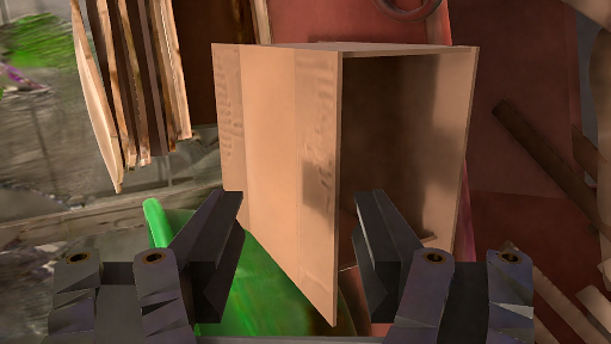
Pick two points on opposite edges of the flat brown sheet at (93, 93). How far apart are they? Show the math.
True size ~ 20.6 cm
Opposite edges: (70, 12), (121, 186)
Size in pixels = sqrt((121 - 70)**2 + (186 - 12)**2) = 181 px
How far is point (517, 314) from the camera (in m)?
0.086
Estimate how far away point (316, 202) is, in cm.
19.2
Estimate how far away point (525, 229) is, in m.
0.677
